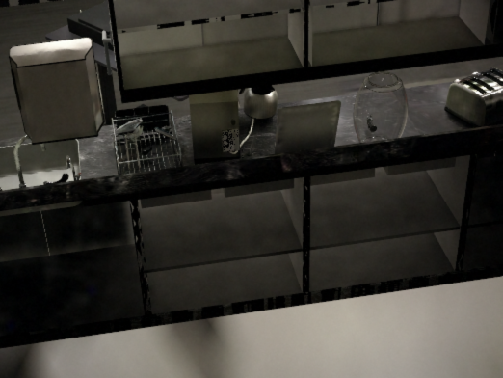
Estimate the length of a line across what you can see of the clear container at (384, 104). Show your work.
Actual span ≈ 23.7 cm
Edges: (353, 109), (407, 102)
Apparent span = √((407 - 353)² + (109 - 102)²) = 54 px
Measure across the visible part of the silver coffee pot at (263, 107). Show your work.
Actual span ≈ 16.1 cm
Edges: (244, 102), (277, 102)
Apparent span = 277 - 244 = 33 px
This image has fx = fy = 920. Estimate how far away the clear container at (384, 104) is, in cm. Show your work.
Depth = focal length · actual span / apparent span = 920 · 23.7 / 54 = 403.8 cm
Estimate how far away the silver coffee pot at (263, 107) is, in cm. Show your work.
Depth = focal length · actual span / apparent span = 920 · 16.1 / 33 = 448.8 cm
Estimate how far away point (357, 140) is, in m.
4.345
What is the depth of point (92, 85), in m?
3.840
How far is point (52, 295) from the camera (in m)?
4.713
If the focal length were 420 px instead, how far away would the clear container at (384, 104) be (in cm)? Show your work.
Depth = focal length · actual span / apparent span = 420 · 23.7 / 54 = 184.3 cm
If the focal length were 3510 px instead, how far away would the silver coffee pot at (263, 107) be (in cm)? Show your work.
Depth = focal length · actual span / apparent span = 3510 · 16.1 / 33 = 1712.5 cm
